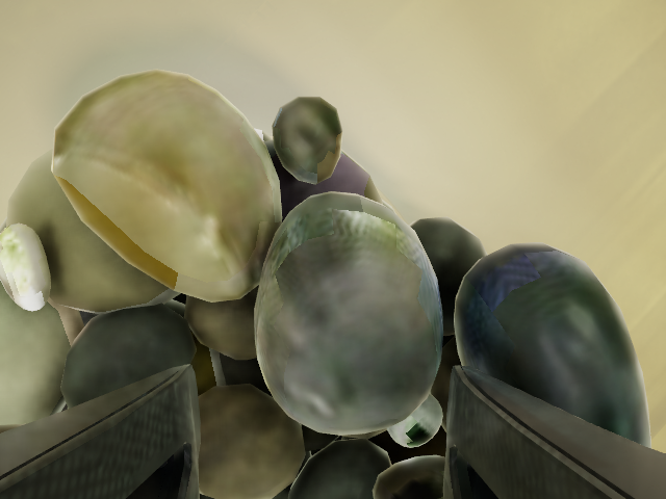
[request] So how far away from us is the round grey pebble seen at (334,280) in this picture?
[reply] 7.5 centimeters, roughly.
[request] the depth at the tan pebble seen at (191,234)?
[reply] 7.9 centimeters or so.
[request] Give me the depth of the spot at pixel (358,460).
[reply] Its depth is about 11.5 centimeters.
